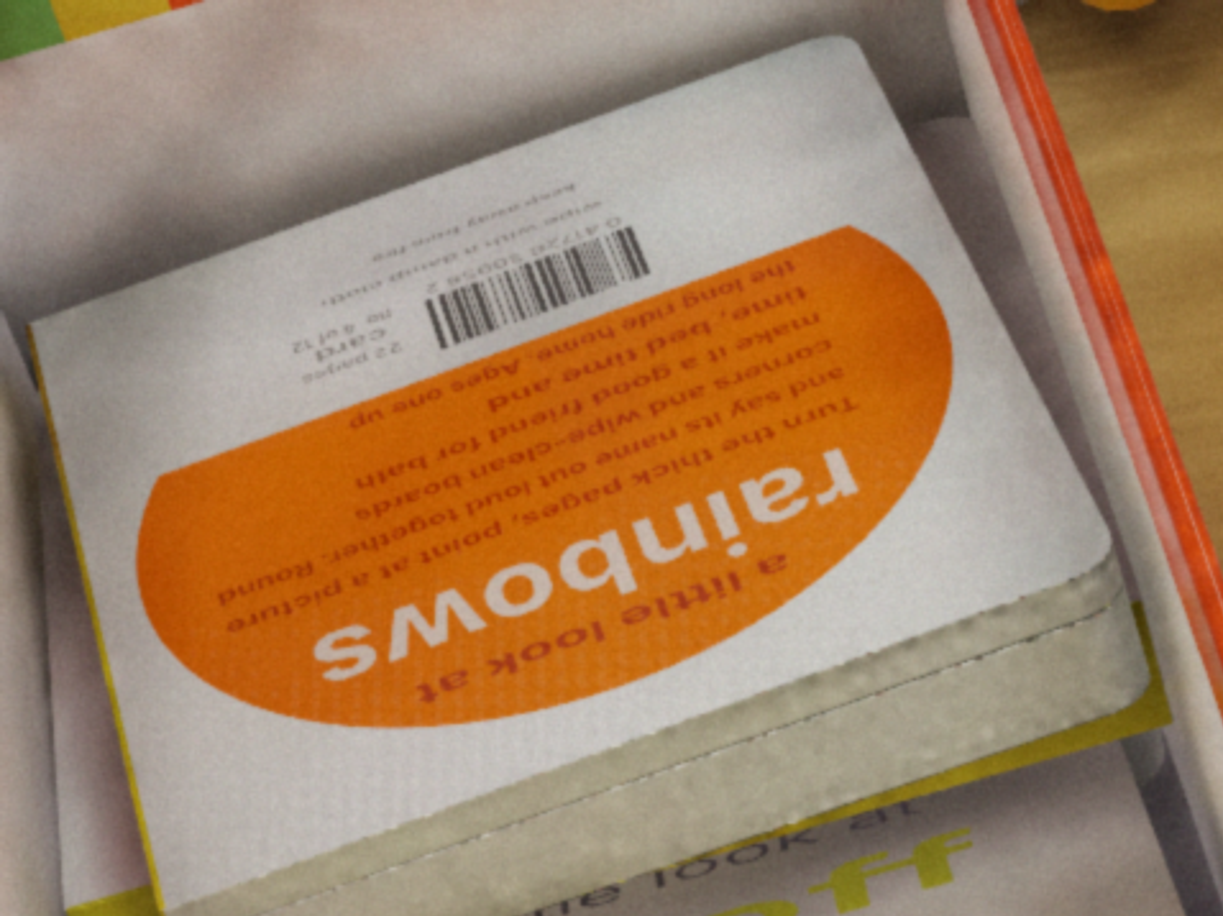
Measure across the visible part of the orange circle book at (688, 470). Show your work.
Actual span ≈ 8.8 cm
Edge pixels: (105, 671), (1018, 357)
Span in pixels = sqrt((1018 - 105)^2 + (671 - 357)^2) = 965 px
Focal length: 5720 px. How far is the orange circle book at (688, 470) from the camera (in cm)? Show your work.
Depth = focal length * actual span / span in pixels = 5720 * 8.8 / 965 = 52.2 cm
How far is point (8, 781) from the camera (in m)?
0.509
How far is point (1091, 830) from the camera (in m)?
0.528
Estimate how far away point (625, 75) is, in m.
0.576
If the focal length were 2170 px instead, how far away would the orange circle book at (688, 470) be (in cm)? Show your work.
Depth = focal length * actual span / span in pixels = 2170 * 8.8 / 965 = 19.8 cm
